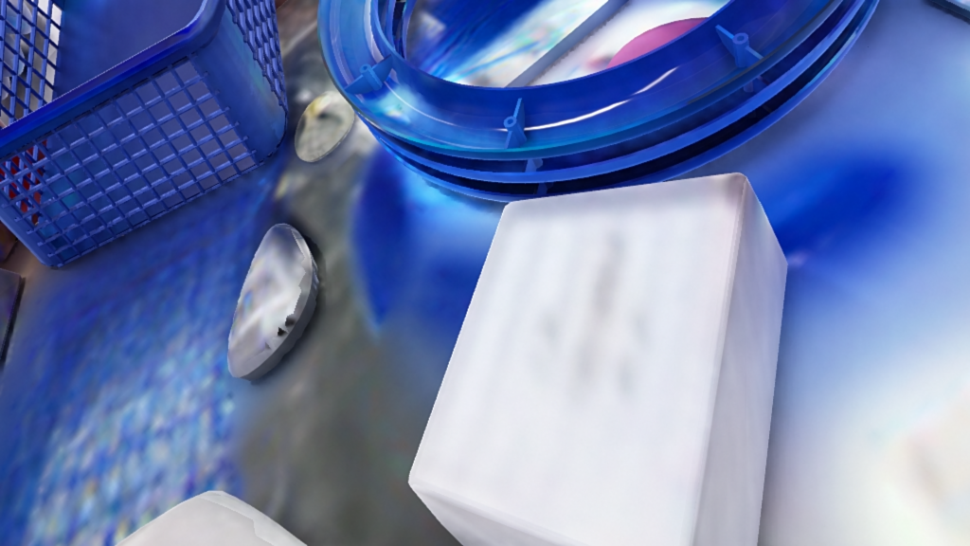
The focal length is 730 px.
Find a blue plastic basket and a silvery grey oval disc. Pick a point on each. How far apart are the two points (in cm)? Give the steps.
Blue plastic basket: pixel (221, 112), depth: about 41.5 cm
Silvery grey oval disc: pixel (280, 320), depth: about 38.2 cm
Offset across the image: about 12.3 cm
Depth offset = 41.5 - 38.2 = 3.3 cm
Distance = sqrt(offset across the image^2 + depth offset^2) = sqrt(12.3^2 + 3.3^2) = 12.7 cm
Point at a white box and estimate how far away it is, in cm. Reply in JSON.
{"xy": [594, 299], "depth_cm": 24.6}
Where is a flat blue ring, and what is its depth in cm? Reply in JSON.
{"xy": [612, 114], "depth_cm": 32.9}
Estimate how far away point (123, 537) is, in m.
0.374
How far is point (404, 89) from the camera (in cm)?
38.7
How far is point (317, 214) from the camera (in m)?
0.439
